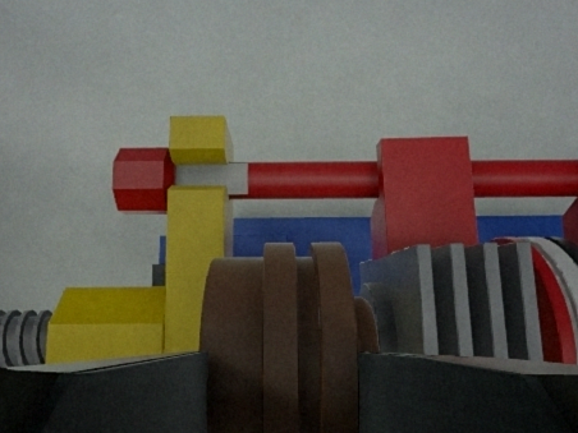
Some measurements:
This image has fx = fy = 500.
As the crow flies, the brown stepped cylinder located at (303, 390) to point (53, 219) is 282 mm.
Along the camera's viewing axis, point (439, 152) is 149 mm out.
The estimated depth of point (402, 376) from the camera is 57 mm.
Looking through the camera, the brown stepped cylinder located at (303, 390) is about 82 mm away.
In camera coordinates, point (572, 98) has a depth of 338 mm.
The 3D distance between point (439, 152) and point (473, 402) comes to 119 mm.
